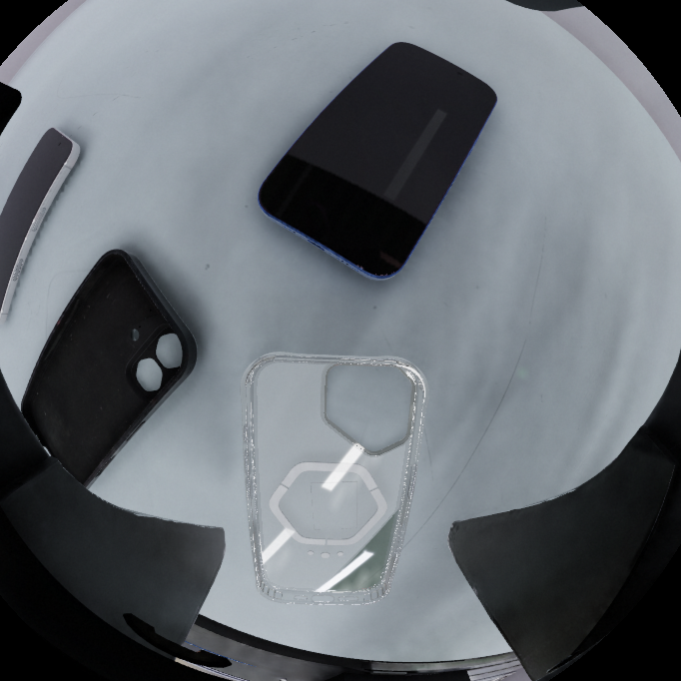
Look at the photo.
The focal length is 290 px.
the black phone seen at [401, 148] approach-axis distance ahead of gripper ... 1.1 inches
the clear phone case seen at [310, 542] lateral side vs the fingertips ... left
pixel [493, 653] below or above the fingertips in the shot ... below
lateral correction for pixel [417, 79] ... right
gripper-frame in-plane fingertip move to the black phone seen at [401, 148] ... 1.2 inches right and 6.1 inches up
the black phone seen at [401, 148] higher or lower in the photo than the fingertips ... higher
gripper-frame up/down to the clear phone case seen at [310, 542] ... 1.6 inches down
